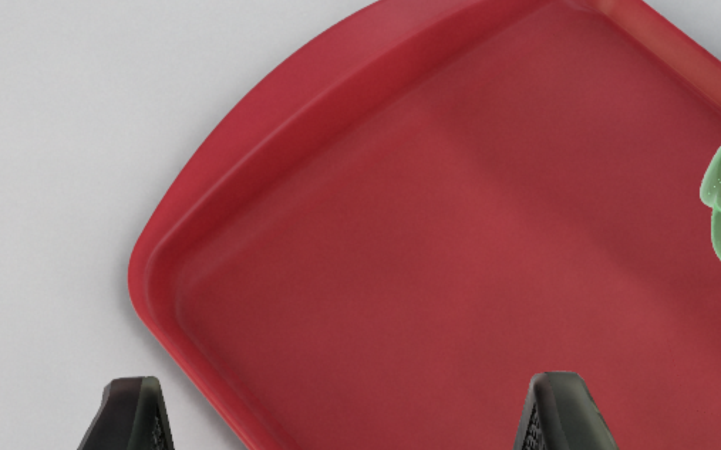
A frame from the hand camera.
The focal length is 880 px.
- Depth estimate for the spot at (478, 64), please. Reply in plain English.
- Somewhere near 38.6 cm.
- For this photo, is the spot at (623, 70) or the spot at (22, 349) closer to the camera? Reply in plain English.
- Should be the spot at (22, 349).
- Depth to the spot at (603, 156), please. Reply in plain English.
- Depth: 37.1 cm.
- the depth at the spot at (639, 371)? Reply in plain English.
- About 32.6 cm.
